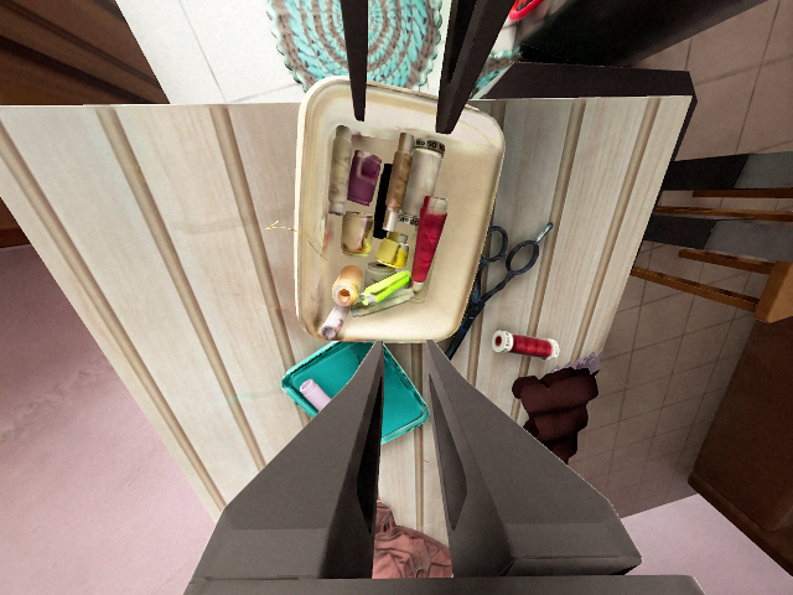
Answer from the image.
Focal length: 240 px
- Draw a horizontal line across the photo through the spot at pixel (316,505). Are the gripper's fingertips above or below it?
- Above
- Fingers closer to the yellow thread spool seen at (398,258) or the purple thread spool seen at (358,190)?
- The yellow thread spool
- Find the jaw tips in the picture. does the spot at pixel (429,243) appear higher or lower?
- Higher
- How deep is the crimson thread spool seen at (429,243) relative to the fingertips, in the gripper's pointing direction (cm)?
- 6.2 centimeters
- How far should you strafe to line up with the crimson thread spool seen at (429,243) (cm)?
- Right 1.7 centimeters
